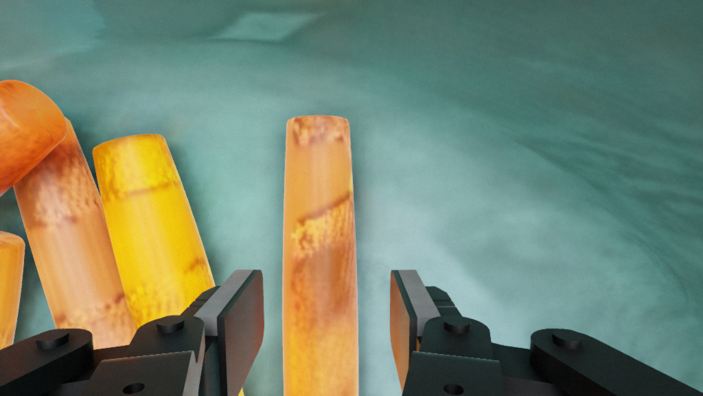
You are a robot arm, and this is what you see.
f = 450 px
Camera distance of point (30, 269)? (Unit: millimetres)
about 180 millimetres
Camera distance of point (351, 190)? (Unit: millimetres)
about 162 millimetres
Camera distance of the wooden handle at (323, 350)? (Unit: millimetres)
about 154 millimetres
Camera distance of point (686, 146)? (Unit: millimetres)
about 123 millimetres
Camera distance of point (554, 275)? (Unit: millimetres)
about 184 millimetres
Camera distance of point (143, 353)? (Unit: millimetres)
about 76 millimetres
